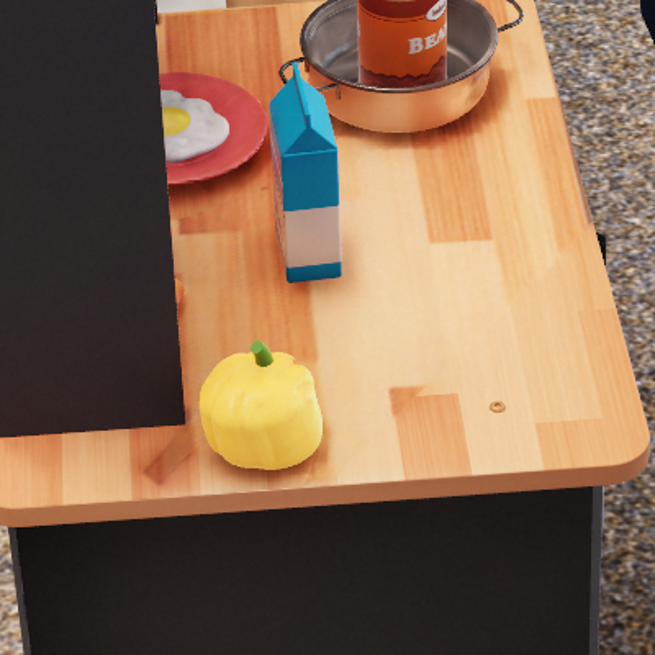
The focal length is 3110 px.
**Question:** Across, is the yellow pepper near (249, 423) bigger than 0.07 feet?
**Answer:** yes

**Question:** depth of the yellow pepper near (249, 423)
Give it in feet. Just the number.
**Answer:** 4.3

